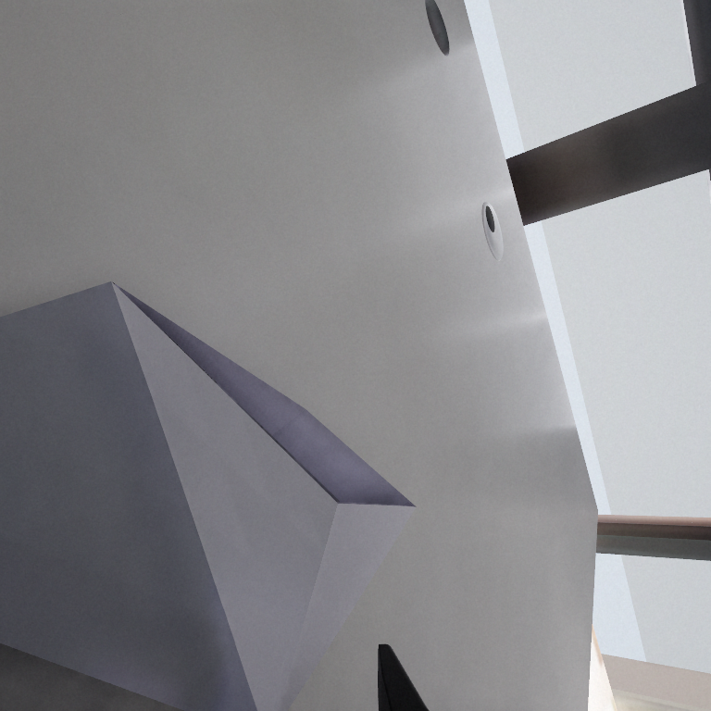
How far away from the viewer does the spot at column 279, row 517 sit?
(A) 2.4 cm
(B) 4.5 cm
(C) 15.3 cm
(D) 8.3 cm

D

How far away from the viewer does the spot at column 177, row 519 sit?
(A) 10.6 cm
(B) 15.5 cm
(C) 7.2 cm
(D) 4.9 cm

C

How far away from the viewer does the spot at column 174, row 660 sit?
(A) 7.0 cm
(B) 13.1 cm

A

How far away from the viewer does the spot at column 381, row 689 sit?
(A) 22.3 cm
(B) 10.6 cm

B

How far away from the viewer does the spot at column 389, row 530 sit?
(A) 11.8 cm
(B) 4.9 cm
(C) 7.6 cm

A

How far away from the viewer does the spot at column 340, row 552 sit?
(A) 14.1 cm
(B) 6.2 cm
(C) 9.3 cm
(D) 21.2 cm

C

